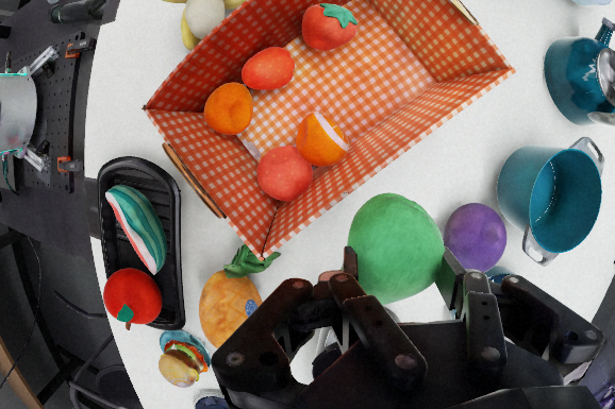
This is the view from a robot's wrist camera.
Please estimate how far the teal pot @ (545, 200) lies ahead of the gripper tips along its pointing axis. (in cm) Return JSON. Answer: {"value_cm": 15.3}
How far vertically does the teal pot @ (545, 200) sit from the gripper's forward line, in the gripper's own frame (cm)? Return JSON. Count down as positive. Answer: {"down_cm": -0.8}
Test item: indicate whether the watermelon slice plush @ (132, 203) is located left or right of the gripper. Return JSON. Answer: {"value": "left"}
